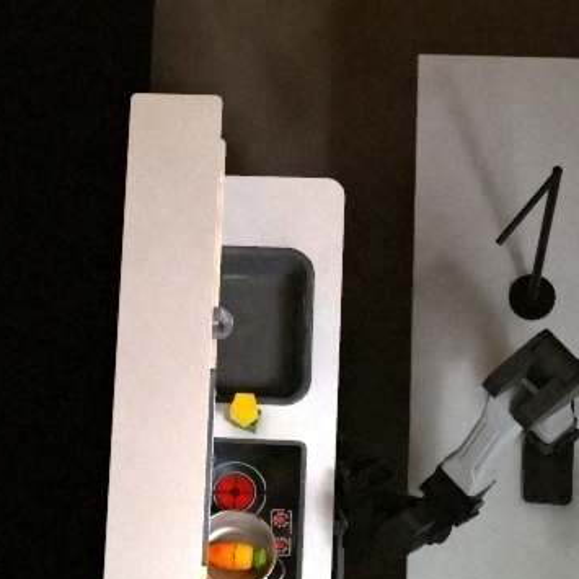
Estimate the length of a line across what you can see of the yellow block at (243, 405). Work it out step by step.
True size ≈ 4.8 cm
Endpoints: (243, 393), (243, 426)
Size in pixels = 426 − 393 = 33 px
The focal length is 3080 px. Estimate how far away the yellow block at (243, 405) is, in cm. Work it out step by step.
Depth = focal length × true size / size in pixels = 3080 × 4.8 / 33 = 448.0 cm
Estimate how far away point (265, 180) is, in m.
4.58
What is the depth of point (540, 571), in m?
4.47
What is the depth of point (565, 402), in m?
4.15
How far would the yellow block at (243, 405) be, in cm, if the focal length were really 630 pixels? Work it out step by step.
Depth = focal length × true size / size in pixels = 630 × 4.8 / 33 = 91.6 cm
